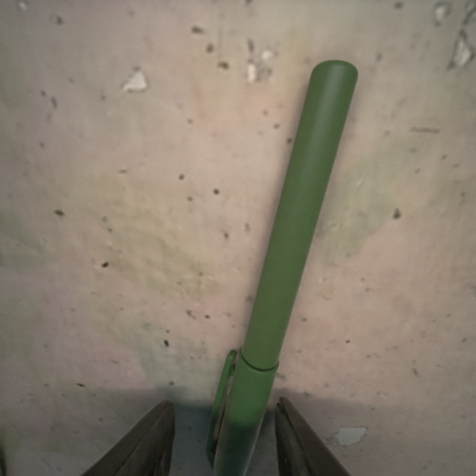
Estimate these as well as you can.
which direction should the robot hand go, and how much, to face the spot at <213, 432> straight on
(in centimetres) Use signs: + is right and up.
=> -0.4, -1.1
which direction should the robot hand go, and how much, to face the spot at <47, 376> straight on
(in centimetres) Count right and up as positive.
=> -7.1, 0.3
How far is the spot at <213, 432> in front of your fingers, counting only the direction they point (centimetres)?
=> 0.8
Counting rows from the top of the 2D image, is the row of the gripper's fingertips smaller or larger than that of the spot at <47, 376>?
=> larger
